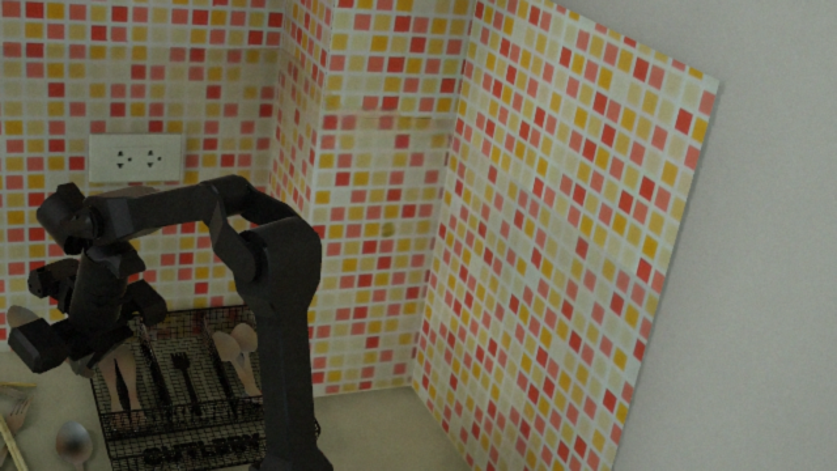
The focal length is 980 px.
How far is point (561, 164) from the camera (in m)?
1.050
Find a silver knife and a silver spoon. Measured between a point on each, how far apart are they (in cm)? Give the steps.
Silver knife: at (120, 361), depth ~ 136.3 cm
Silver spoon: at (68, 446), depth ~ 118.8 cm
Gap across the image ~ 8.1 cm
Depth gap = 136.3 - 118.8 = 17.5 cm
Straight-line distance = sqrt(gap across the image**2 + depth gap**2) = sqrt(8.1**2 + 17.5**2) = 19.3 cm
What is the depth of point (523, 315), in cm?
113.7
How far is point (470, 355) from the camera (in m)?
1.262
